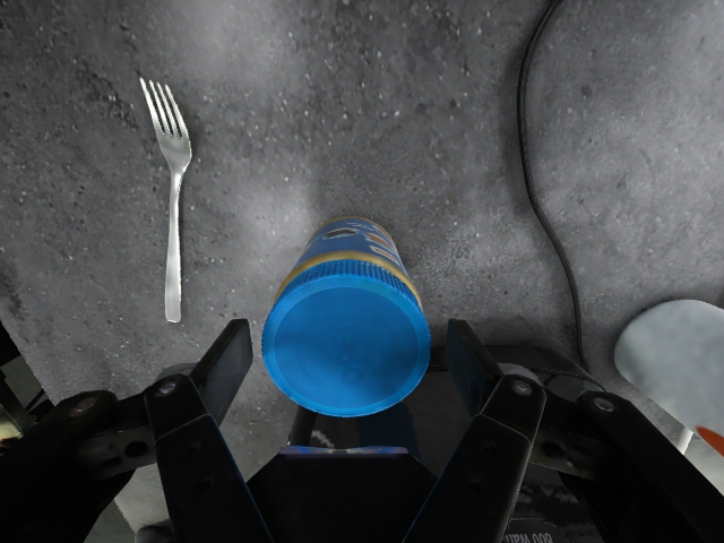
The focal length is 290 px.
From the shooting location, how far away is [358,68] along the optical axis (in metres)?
0.191

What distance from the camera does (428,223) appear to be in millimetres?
230

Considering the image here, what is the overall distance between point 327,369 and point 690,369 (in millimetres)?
265

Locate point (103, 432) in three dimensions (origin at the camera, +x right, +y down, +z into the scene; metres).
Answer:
(-0.067, 0.042, 0.073)

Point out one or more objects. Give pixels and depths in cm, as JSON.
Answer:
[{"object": "silver fork", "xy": [180, 161], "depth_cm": 20.5}, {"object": "blue jar lid", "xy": [369, 358], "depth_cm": 12.6}, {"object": "black toaster cord", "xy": [524, 137], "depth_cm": 20.1}, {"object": "peanut butter jar", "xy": [365, 234], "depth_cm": 17.1}]

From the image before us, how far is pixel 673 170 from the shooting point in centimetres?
22.1

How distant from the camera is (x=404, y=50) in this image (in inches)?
7.43

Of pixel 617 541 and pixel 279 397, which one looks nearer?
pixel 617 541

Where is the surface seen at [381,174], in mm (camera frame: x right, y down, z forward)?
(14, -72, 216)

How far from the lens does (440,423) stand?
192 millimetres

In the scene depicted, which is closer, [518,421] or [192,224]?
[518,421]

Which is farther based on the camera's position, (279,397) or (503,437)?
(279,397)

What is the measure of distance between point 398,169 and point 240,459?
345 millimetres

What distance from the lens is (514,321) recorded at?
26.4 centimetres

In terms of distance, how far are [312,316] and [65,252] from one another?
253mm

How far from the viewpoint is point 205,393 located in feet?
0.286

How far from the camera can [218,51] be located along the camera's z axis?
18.5 cm

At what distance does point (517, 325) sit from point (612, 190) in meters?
0.127
